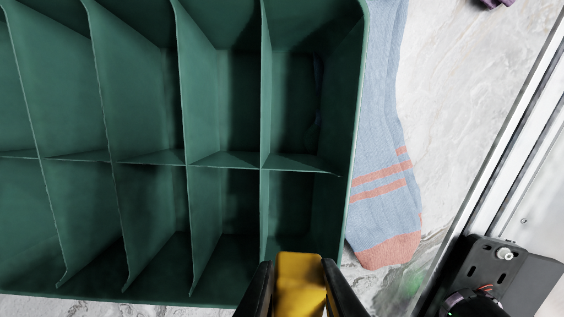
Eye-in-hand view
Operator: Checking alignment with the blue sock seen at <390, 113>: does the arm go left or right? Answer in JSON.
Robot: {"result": "right"}
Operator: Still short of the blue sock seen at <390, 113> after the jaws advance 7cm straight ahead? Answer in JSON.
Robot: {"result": true}
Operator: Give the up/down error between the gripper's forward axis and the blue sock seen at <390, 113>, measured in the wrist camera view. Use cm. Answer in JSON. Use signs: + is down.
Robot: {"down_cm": -5.9}
